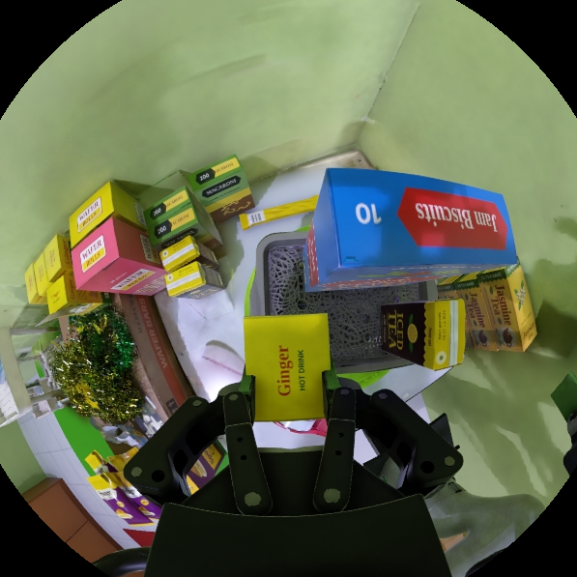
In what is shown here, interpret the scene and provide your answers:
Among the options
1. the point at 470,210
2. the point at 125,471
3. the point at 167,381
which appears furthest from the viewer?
the point at 167,381

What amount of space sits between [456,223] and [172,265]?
36.7 centimetres

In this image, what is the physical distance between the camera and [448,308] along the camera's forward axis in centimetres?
17.2

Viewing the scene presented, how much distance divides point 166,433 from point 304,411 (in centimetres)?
7.9

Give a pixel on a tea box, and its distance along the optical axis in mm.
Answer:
(493, 284), 250 mm

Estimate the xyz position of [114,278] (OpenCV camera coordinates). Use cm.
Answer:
(-27.0, -1.6, 28.9)

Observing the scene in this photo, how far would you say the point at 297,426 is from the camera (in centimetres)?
34.5

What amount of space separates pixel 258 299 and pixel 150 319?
303 mm

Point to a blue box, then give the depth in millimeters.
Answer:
(430, 219), 102 millimeters

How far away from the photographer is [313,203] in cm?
45.4

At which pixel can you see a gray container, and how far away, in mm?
(260,283), 287 mm

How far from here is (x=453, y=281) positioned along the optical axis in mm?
345

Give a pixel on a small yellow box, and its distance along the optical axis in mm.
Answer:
(296, 360), 128 mm

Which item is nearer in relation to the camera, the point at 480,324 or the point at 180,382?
the point at 480,324

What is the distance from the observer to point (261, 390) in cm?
12.5

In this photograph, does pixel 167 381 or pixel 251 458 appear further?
pixel 167 381

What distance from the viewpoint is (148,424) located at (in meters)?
0.33

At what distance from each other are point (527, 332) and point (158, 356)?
0.66 metres

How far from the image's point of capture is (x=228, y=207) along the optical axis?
16.69 inches

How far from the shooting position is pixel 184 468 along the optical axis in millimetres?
79

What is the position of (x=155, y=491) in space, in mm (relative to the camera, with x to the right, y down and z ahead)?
(-50, 76, 53)
